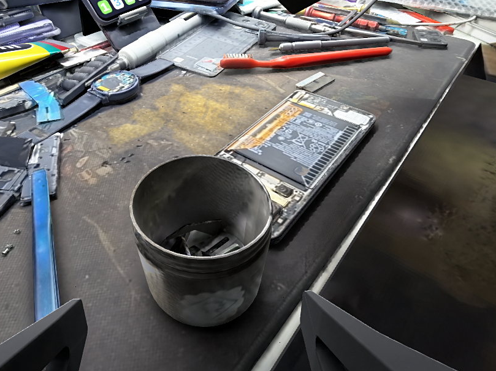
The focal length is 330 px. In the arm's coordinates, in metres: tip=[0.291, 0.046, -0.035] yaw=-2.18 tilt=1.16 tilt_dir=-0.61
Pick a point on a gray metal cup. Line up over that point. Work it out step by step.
Gray metal cup: pixel (189, 190)
Going straight down, the gripper lands at: (197, 355)
Offset right in the image ≈ -0.002 m
Offset up in the image ≈ 0.068 m
Image right, in the arm's axes = (cos(yaw), sin(yaw)) = (cos(-2.18), sin(-2.18)) = (-0.572, -0.820)
Image up, in the arm's axes = (-sin(yaw), cos(yaw)) = (0.820, -0.572)
Move = offset right × image right + offset up × image up = -0.002 × (-0.572, -0.820) + 0.068 × (0.820, -0.572) = (0.057, -0.037) m
Goal = tip + move = (0.291, 0.046) + (0.057, -0.037) = (0.348, 0.009) m
Distance to move = √(0.057² + (-0.037)²) = 0.068 m
Lined up before moving (within 0.02 m)? 0.068 ≥ 0.02, so no
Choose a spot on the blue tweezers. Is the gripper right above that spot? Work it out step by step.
Blue tweezers: pixel (45, 287)
Going straight down, the gripper lands at: (197, 355)
Offset right in the image ≈ -0.072 m
Offset up in the image ≈ 0.029 m
Image right, in the arm's axes = (cos(yaw), sin(yaw)) = (cos(-2.18), sin(-2.18)) = (-0.572, -0.820)
Image up, in the arm's axes = (-sin(yaw), cos(yaw)) = (0.820, -0.572)
Move = offset right × image right + offset up × image up = -0.072 × (-0.572, -0.820) + 0.029 × (0.820, -0.572) = (0.065, 0.042) m
Goal = tip + move = (0.291, 0.046) + (0.065, 0.042) = (0.356, 0.088) m
Distance to move = √(0.065² + 0.042²) = 0.077 m
Lined up (within 0.02 m)? 0.077 ≥ 0.02, so no
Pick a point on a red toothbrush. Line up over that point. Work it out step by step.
Red toothbrush: pixel (331, 57)
Going straight down, the gripper lands at: (197, 355)
Offset right in the image ≈ 0.140 m
Offset up in the image ≈ 0.280 m
Image right, in the arm's axes = (cos(yaw), sin(yaw)) = (cos(-2.18), sin(-2.18)) = (-0.572, -0.820)
Image up, in the arm's axes = (-sin(yaw), cos(yaw)) = (0.820, -0.572)
Move = offset right × image right + offset up × image up = 0.140 × (-0.572, -0.820) + 0.280 × (0.820, -0.572) = (0.150, -0.275) m
Goal = tip + move = (0.291, 0.046) + (0.150, -0.275) = (0.441, -0.229) m
Distance to move = √(0.150² + (-0.275)²) = 0.313 m
Lined up before moving (within 0.02 m)? 0.313 ≥ 0.02, so no
